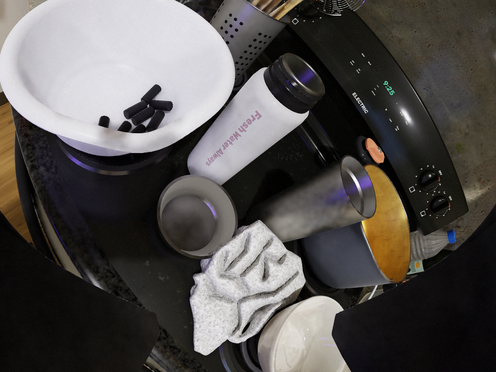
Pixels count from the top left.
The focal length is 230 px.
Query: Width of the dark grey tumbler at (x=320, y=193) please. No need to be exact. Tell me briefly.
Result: I'd say 7 centimetres.
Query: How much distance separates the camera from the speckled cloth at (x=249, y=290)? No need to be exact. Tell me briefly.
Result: Close to 28 centimetres.
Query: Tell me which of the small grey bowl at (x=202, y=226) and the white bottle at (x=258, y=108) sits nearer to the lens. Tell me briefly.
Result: The white bottle is in front.
